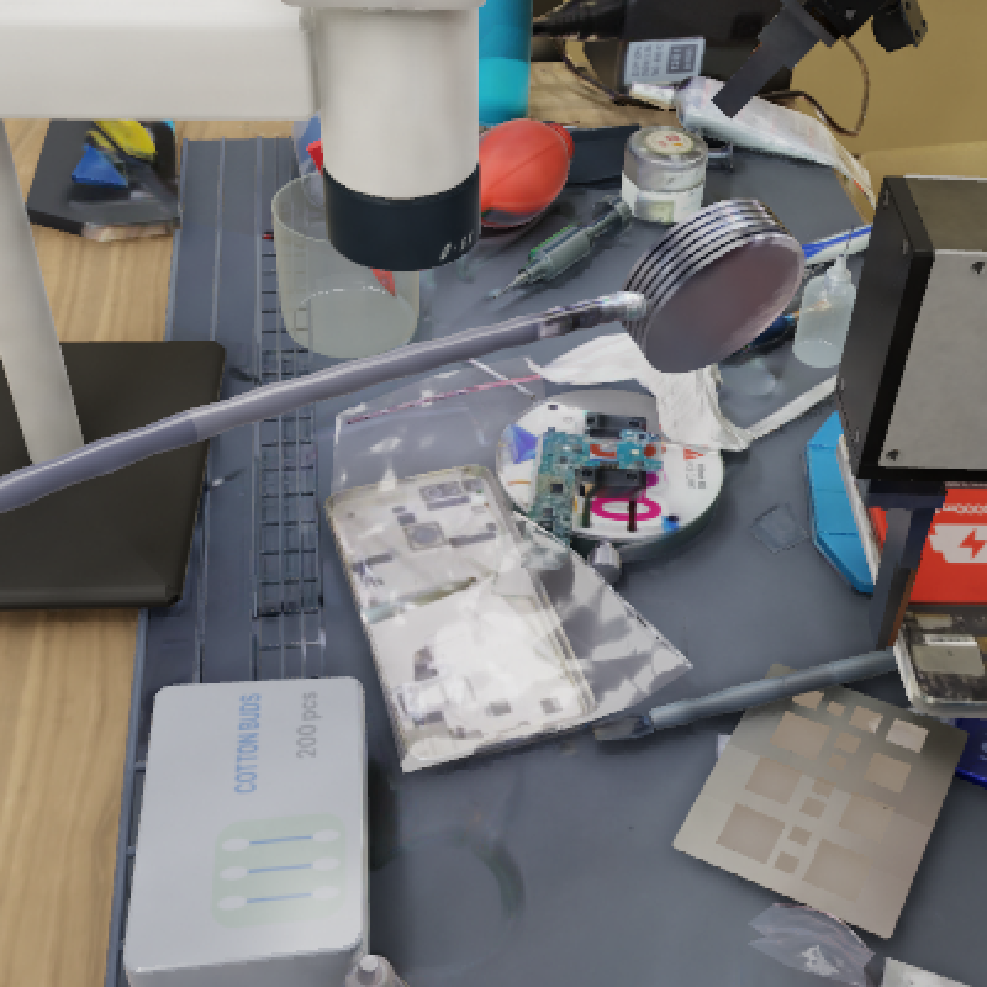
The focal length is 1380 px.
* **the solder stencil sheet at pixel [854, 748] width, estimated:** 8.2 cm
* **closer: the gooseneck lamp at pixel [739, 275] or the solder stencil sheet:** the gooseneck lamp
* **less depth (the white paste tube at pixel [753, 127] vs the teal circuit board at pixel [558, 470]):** the teal circuit board
